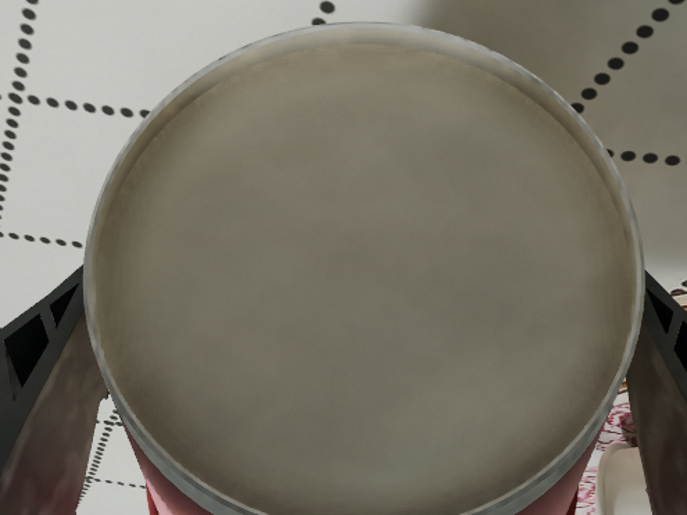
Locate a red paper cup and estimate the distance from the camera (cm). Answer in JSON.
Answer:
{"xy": [293, 383], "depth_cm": 10.7}

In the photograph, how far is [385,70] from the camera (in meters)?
0.123

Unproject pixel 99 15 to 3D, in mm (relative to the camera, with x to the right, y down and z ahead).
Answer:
(-53, -52, 213)

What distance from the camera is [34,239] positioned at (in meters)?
0.288

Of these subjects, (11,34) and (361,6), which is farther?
(11,34)

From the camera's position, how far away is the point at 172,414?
0.347ft

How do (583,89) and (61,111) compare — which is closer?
(583,89)

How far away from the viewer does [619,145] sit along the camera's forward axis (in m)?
0.215

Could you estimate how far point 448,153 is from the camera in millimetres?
118

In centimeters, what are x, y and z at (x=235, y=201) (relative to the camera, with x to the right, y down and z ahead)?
(-1.3, -0.7, 11.6)

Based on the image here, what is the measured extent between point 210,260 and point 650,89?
124mm

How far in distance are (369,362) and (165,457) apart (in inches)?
0.94

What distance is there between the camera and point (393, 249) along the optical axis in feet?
0.371

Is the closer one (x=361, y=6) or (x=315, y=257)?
(x=315, y=257)

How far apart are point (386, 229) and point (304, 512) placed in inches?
1.32

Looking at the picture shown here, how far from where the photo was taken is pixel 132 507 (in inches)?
17.58

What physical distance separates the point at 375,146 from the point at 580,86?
0.327 feet

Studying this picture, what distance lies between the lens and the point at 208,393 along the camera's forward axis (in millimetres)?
107
